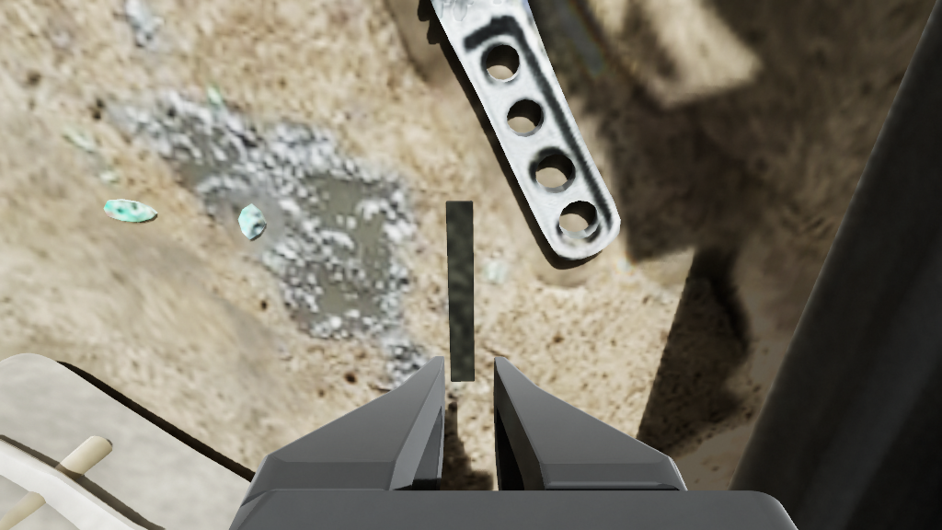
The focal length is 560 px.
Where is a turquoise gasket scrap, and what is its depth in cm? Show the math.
Pixel: (126, 211)
Endpoints: (103, 207), (155, 215)
Size in the image = sqrt((155 - 103)^2 + (215 - 207)^2) = 53 px
Real size: about 2.0 cm
Distance = focal length * real size / size in the image = 560 * 2.0 / 53 = 21.1 cm
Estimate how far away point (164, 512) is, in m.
0.210
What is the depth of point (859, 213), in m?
0.148
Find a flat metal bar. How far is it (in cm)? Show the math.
Pixel: (491, 30)
Endpoints: (496, 134), (565, 101)
Size in the image = sqrt((565 - 496)^2 + (134 - 101)^2) = 76 px
Real size: about 2.7 cm
Distance = focal length * real size / size in the image = 560 * 2.7 / 76 = 19.9 cm
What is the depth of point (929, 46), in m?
0.132
